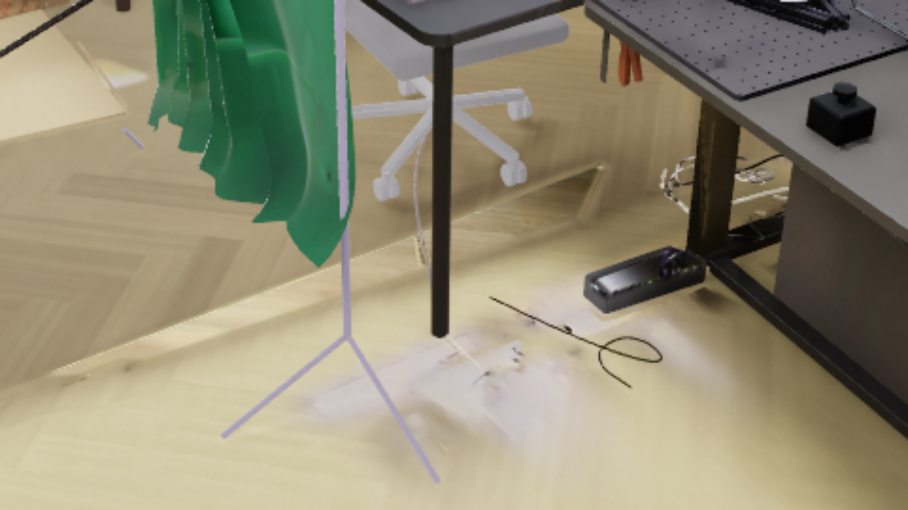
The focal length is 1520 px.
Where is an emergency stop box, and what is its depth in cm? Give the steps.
Pixel: (840, 114)
Edge pixels: (819, 94), (862, 137)
Size in pixels = sqrt((862 - 819)^2 + (137 - 94)^2) = 61 px
Real size: about 9.8 cm
Distance = focal length * real size / size in pixels = 1520 * 9.8 / 61 = 244.2 cm
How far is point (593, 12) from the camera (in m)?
2.94
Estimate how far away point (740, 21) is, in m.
2.87
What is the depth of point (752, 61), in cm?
272.9
